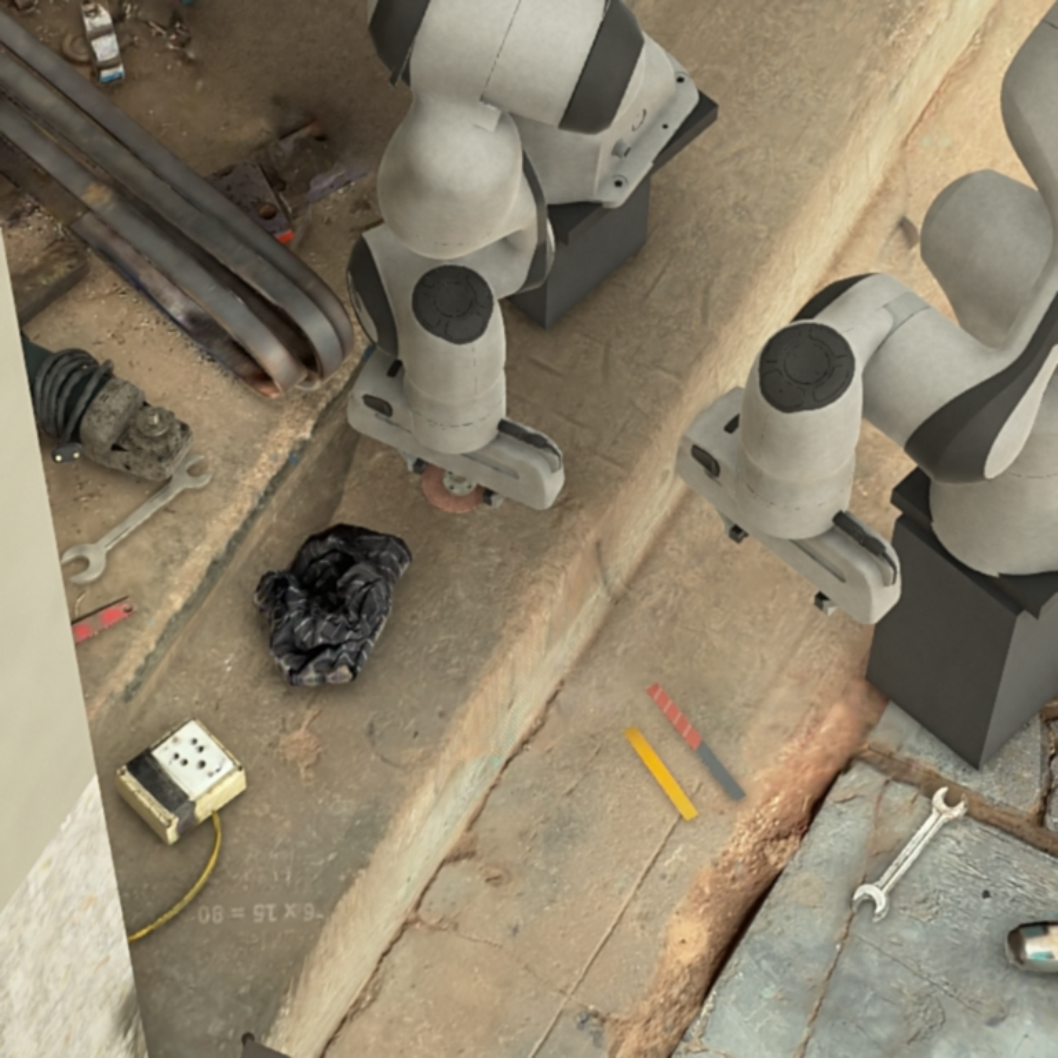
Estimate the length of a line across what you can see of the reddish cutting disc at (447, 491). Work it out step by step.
True size ≈ 5.9 cm
Edge pixels: (420, 479), (479, 505)
Apparent size = √((479 - 420)² + (505 - 479)²) = 64 px
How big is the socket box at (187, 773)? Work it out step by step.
True size ≈ 9.5 cm
Edge pixels: (136, 812), (223, 747)
Apparent size = √((223 - 136)² + (812 - 747)²) = 109 px
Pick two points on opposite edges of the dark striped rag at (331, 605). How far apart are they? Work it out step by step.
True size ≈ 11.9 cm
Edge pixels: (261, 575), (382, 627)
Apparent size = √((382 - 261)² + (627 - 575)²) = 132 px
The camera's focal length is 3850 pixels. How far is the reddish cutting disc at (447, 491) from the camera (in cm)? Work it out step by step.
Depth = focal length · true size / apparent size = 3850 · 5.9 / 64 = 354.9 cm
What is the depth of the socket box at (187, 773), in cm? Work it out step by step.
Depth = focal length · true size / apparent size = 3850 · 9.5 / 109 = 335.6 cm
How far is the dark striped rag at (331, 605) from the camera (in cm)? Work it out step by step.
Depth = focal length · true size / apparent size = 3850 · 11.9 / 132 = 347.1 cm
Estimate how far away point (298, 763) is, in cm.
341.3
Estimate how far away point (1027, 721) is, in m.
3.61
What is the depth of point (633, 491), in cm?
360.5
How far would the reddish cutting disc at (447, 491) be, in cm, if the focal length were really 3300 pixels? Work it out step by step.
Depth = focal length · true size / apparent size = 3300 · 5.9 / 64 = 304.2 cm
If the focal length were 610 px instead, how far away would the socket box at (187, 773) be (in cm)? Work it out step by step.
Depth = focal length · true size / apparent size = 610 · 9.5 / 109 = 53.2 cm
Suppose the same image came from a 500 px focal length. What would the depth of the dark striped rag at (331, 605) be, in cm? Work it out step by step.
Depth = focal length · true size / apparent size = 500 · 11.9 / 132 = 45.1 cm
